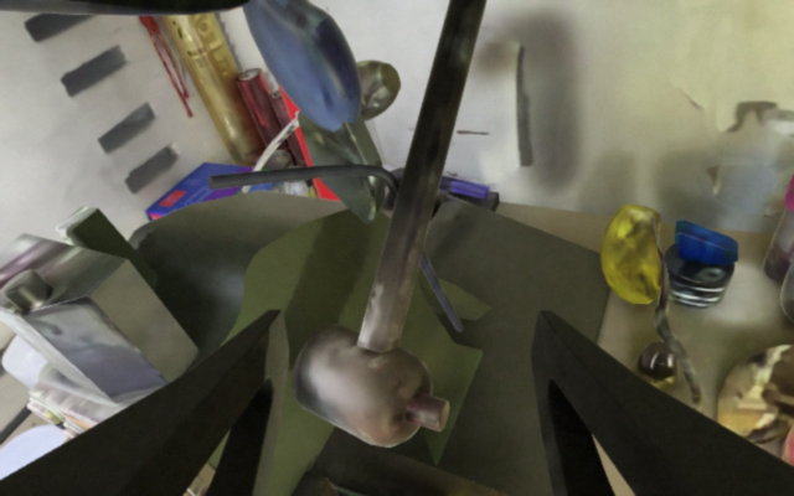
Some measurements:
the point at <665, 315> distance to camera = 0.396 m
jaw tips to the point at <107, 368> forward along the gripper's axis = 0.037 m
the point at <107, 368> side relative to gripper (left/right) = left
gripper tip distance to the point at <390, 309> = 0.093 m
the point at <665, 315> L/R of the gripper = right
